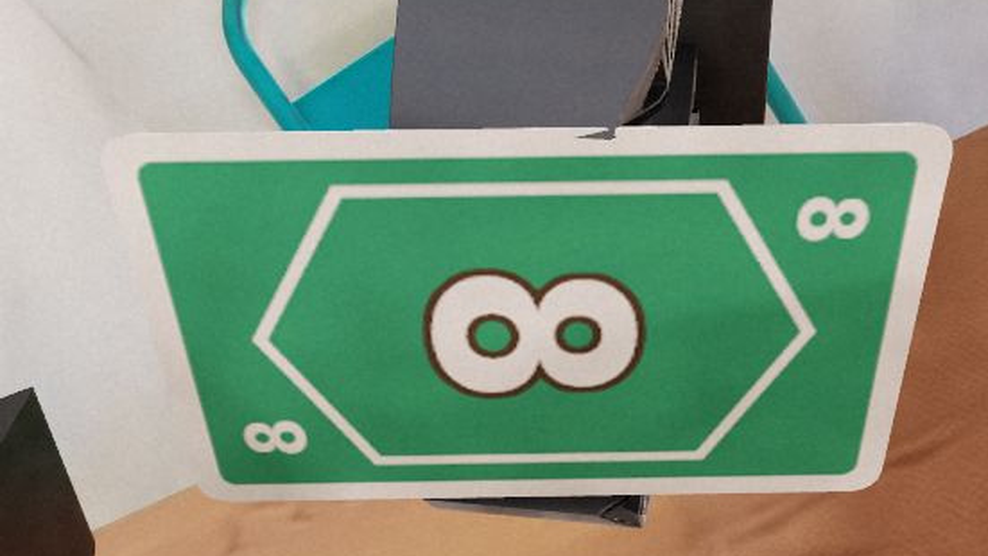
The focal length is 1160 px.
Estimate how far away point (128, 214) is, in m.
0.117
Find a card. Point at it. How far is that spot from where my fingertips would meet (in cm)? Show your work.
Where the fingertips would meet: pixel (560, 316), depth ≈ 13.4 cm
Card: pixel (734, 327), depth ≈ 12.7 cm
Forward = object depth − fingertip depth = 12.7 − 13.4 = -0.7 cm
Right of the fingertips ≈ 1.9 cm
Down from the fingertips ≈ 0.1 cm
Straight-line distance = √(forward² + right² + down²) = √((-0.7)² + 1.9² + 0.1²) = 2.0 cm
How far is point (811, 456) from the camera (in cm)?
14.0
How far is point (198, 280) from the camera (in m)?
0.122
